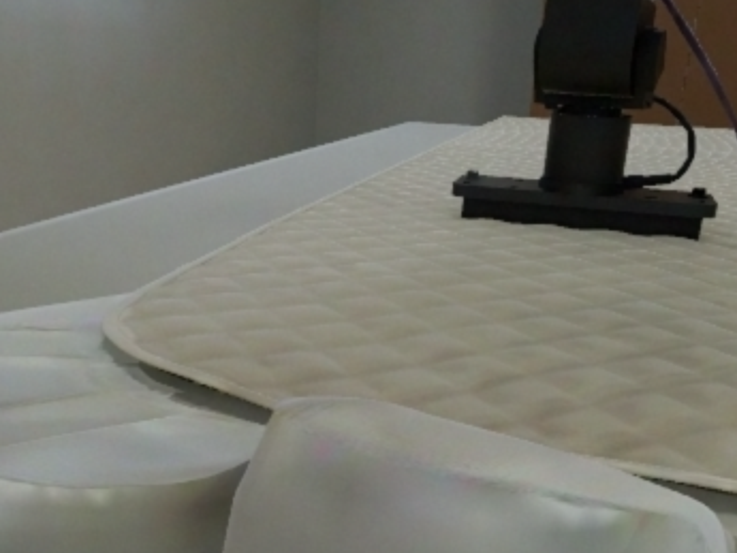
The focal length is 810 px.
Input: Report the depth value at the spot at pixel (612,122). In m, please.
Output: 0.639
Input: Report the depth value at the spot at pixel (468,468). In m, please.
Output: 0.158
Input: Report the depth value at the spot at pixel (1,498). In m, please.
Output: 0.193
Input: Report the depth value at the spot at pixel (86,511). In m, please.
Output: 0.194
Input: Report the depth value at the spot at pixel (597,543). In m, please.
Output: 0.149
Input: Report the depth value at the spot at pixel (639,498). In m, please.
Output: 0.164
